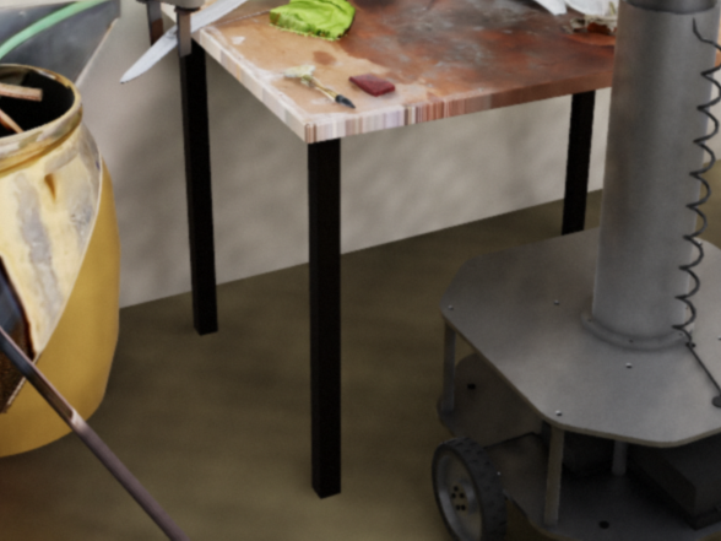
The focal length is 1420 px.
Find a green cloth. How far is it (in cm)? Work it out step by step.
Pixel: (328, 21)
Edges: (282, 6), (354, 19)
Size in the image = sqrt((354 - 282)^2 + (19 - 6)^2) = 73 px
Real size: about 13.9 cm
Depth = focal length * real size / size in the image = 1420 * 13.9 / 73 = 270.4 cm
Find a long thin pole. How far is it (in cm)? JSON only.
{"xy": [129, 480], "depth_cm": 234.1}
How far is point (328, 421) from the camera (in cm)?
244.8
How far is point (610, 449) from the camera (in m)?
2.382
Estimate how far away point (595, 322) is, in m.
2.373
